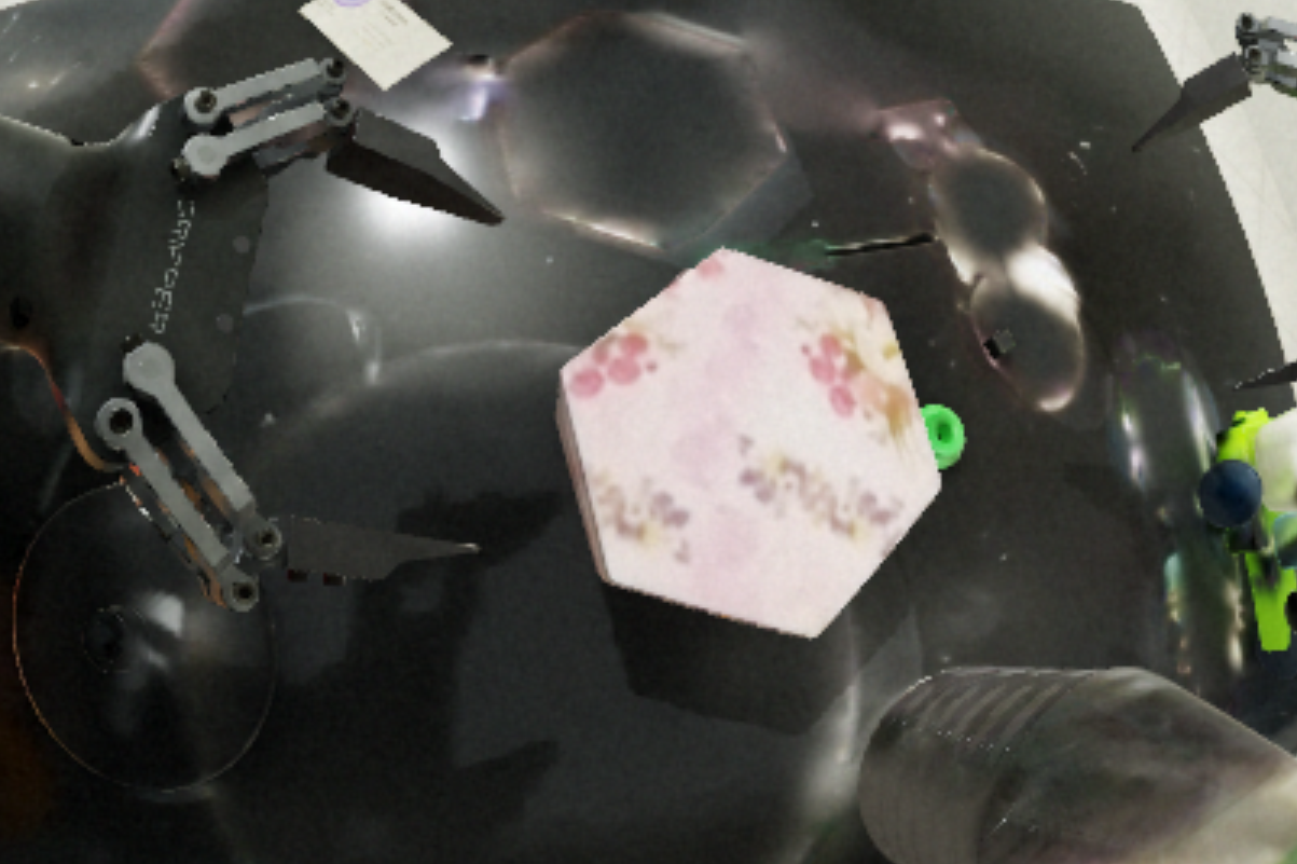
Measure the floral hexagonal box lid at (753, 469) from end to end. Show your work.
Real span ≈ 14.5 cm
Opposite edges: (696, 265), (801, 636)
Span in the image = √((801 - 696)² + (636 - 265)²) = 386 px
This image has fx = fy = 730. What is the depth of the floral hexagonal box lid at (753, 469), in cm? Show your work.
Depth = focal length · real span / span in the image = 730 · 14.5 / 386 = 27.4 cm
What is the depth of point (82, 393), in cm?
12.4
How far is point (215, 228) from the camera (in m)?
0.153
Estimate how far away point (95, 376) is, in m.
0.127
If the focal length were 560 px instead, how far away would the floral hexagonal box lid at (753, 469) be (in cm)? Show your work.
Depth = focal length · real span / span in the image = 560 · 14.5 / 386 = 21.0 cm
